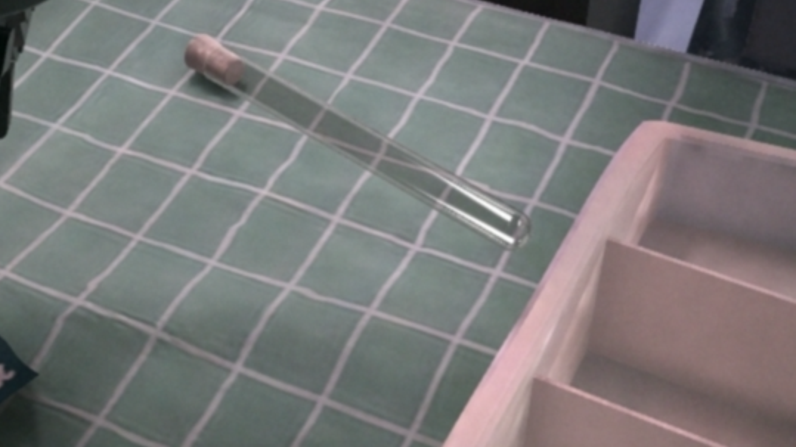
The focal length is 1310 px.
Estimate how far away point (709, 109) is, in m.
0.662
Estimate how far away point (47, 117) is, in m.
0.670
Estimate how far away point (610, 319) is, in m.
0.304
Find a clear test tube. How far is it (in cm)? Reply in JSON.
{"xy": [517, 235], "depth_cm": 58.0}
